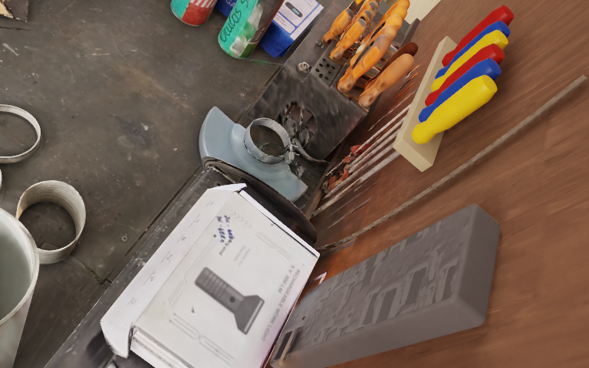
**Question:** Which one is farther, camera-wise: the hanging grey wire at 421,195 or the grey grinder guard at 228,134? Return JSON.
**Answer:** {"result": "grey grinder guard"}

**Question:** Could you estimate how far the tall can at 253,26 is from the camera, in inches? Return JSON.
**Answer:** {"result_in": 30.1}

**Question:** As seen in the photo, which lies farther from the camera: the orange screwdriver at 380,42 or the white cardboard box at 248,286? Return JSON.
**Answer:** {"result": "orange screwdriver"}

